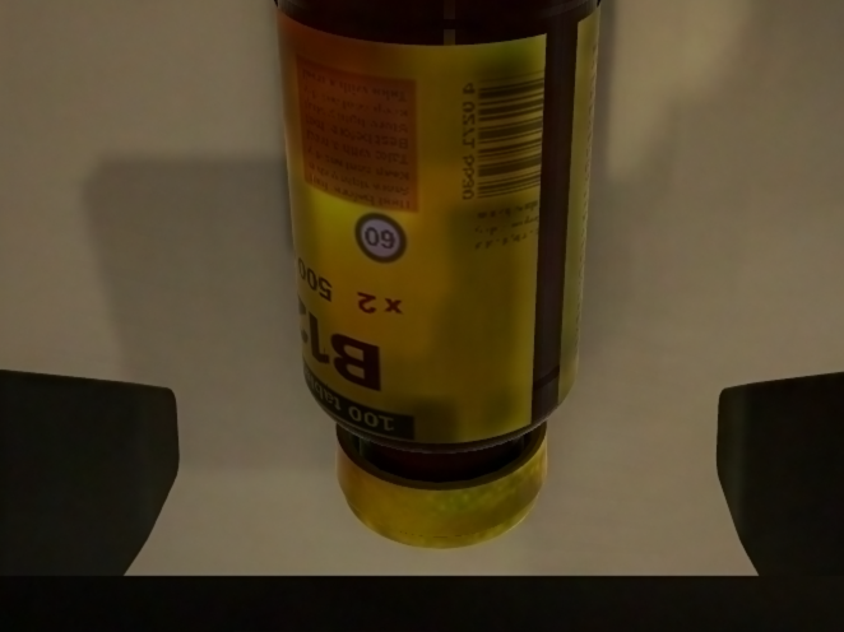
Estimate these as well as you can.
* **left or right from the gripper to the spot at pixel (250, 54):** left
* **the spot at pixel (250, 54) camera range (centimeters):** 21
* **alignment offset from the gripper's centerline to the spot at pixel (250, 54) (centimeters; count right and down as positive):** [-4, -4]
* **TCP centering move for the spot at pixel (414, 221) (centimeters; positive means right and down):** [-1, -2]
